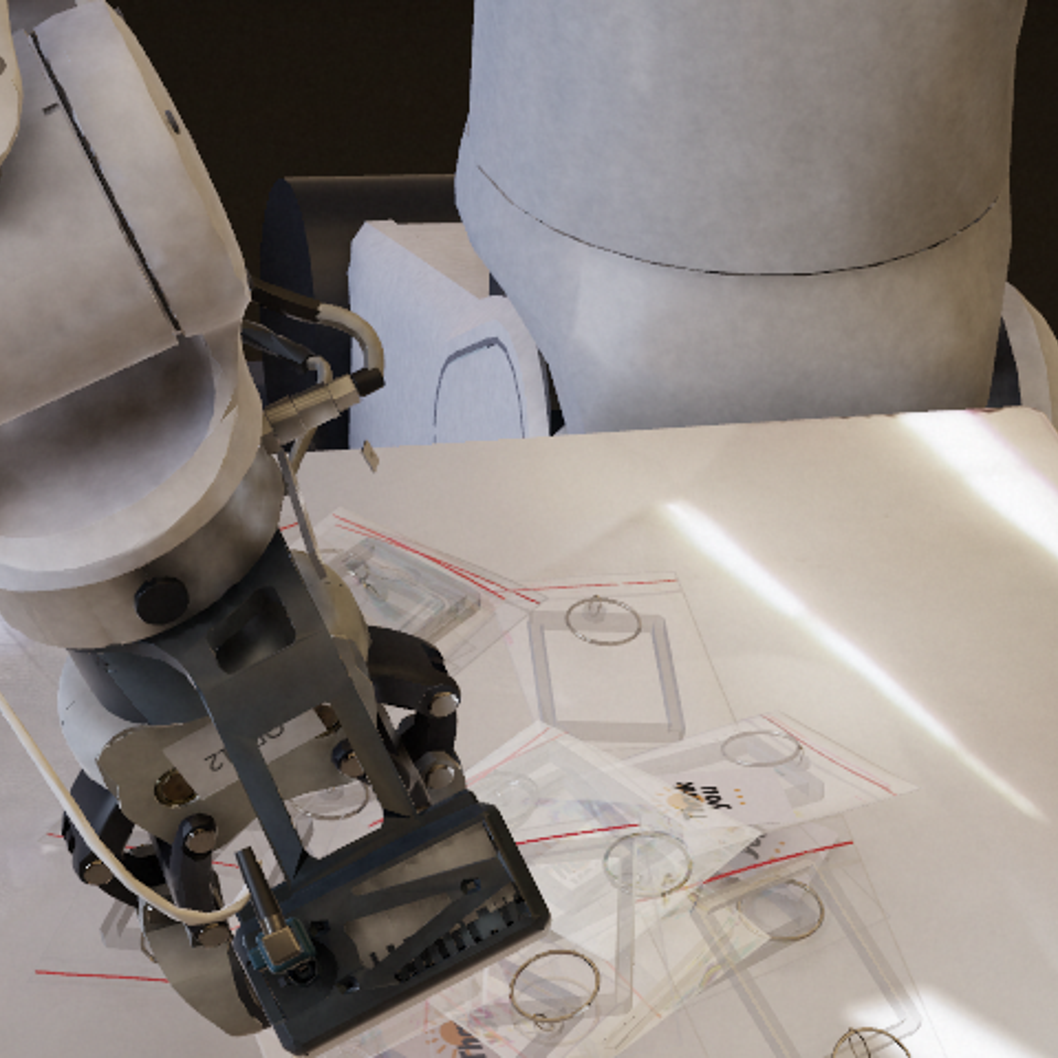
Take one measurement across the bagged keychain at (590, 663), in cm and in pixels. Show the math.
Actual size ~ 6.4 cm
Opposite edges: (513, 670), (707, 654)
Size in pixels = sqrt((707 - 513)**2 + (670 - 654)**2) = 195 px
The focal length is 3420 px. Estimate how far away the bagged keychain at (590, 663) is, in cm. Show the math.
Distance from the camera = focal length * actual size / size in pixels = 3420 * 6.4 / 195 = 112.2 cm
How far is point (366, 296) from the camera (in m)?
1.681
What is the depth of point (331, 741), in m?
0.860
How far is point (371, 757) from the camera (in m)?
0.787
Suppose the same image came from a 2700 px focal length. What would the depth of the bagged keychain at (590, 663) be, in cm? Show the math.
Distance from the camera = focal length * actual size / size in pixels = 2700 * 6.4 / 195 = 88.6 cm
